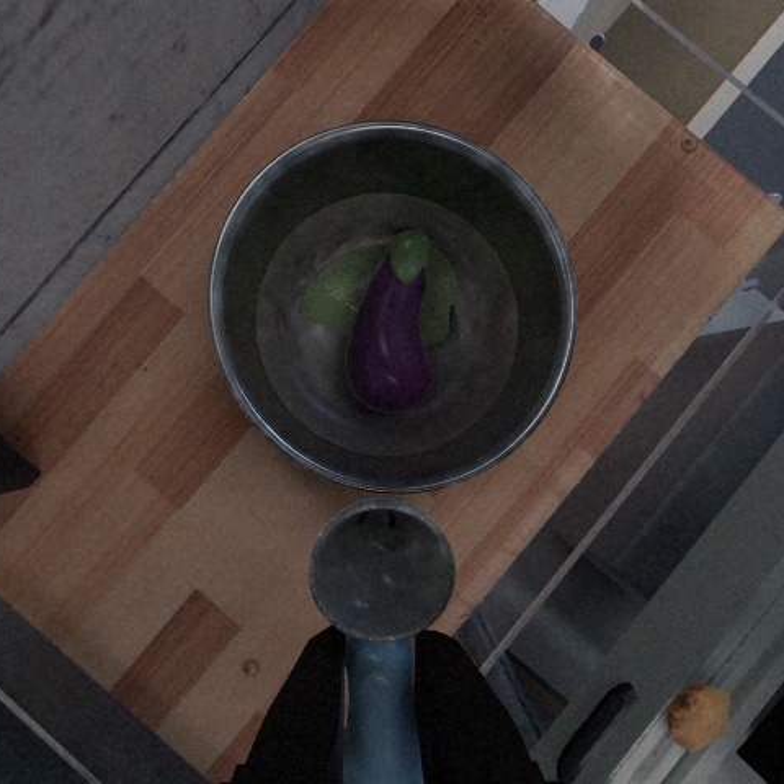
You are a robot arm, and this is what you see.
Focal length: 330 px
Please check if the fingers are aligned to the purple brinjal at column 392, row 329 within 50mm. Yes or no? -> no
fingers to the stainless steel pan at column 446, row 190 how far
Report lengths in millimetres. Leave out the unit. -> 160
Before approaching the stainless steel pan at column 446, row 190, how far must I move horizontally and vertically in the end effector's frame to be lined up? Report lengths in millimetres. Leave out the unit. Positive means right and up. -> 26, 156
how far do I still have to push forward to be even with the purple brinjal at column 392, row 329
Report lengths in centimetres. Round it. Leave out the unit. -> 4
